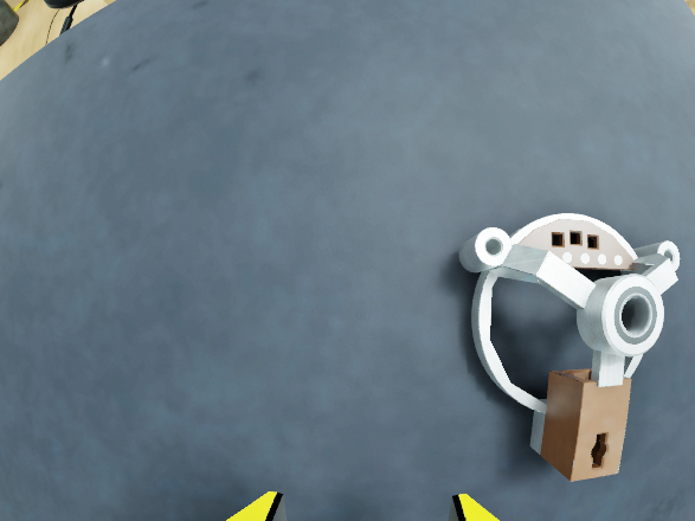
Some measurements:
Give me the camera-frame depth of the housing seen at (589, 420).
Around 4.9 inches
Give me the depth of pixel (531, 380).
Around 6.8 inches
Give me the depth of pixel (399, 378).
Around 7.0 inches
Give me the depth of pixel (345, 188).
Around 7.5 inches
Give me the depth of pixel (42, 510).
Around 7.1 inches
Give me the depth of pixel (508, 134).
Around 7.4 inches
